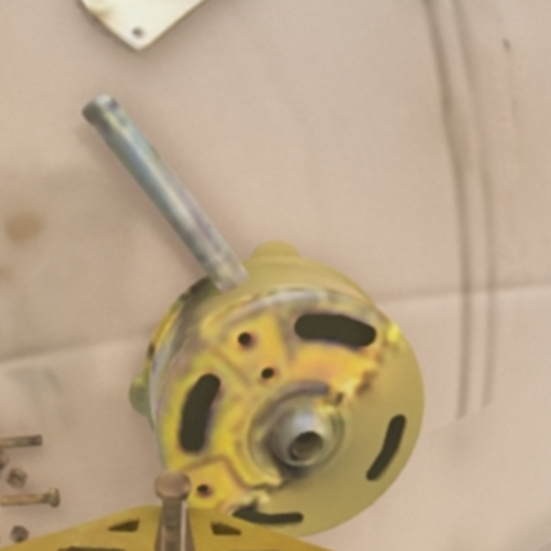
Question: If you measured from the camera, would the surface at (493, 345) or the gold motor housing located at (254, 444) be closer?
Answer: gold motor housing located at (254, 444)

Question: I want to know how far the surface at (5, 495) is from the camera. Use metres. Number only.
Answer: 0.126

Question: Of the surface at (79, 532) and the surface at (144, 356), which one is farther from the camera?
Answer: surface at (144, 356)

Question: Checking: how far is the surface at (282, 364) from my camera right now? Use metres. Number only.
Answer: 0.107

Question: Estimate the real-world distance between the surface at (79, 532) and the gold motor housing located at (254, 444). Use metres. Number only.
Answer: 0.054

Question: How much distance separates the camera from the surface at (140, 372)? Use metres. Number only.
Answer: 0.132

